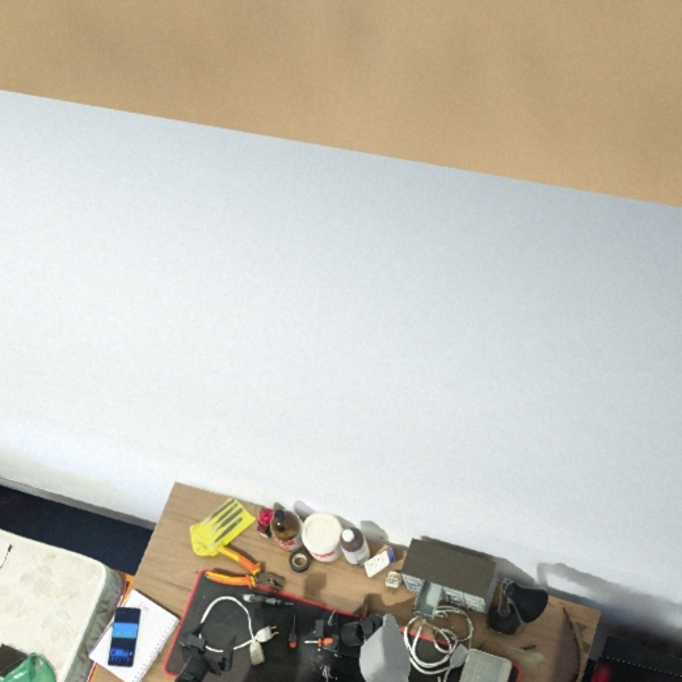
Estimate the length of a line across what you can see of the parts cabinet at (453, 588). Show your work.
Actual size ≈ 24.2 cm
Edge pixels: (400, 572), (491, 599)
Size in pixels = √((491 − 400)² + (599 − 572)²) = 95 px
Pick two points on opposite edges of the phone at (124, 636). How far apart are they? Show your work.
Actual size ≈ 16.4 cm
Edge pixels: (120, 667), (128, 607)
Size in pixels = √((128 − 120)² + (667 − 607)²) = 61 px
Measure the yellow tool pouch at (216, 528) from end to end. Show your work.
Actual size ≈ 18.7 cm
Edge pixels: (193, 550), (242, 505)
Size in pixels = √((242 − 193)² + (550 − 505)²) = 67 px
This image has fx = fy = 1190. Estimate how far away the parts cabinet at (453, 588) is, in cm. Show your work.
Depth = focal length × actual size ÷ size in pixels = 1190 × 24.2 ÷ 95 = 303.1 cm
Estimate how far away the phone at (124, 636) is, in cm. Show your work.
Depth = focal length × actual size ÷ size in pixels = 1190 × 16.4 ÷ 61 = 319.9 cm
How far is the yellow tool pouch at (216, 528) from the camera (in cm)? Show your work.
Depth = focal length × actual size ÷ size in pixels = 1190 × 18.7 ÷ 67 = 332.1 cm
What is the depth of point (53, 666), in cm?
354.6
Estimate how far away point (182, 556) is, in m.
3.322
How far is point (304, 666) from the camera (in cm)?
312.9
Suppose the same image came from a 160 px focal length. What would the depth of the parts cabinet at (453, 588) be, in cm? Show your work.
Depth = focal length × actual size ÷ size in pixels = 160 × 24.2 ÷ 95 = 40.8 cm
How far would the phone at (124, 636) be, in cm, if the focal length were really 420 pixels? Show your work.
Depth = focal length × actual size ÷ size in pixels = 420 × 16.4 ÷ 61 = 112.9 cm
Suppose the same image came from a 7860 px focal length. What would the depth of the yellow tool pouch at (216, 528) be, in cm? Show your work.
Depth = focal length × actual size ÷ size in pixels = 7860 × 18.7 ÷ 67 = 2193.8 cm
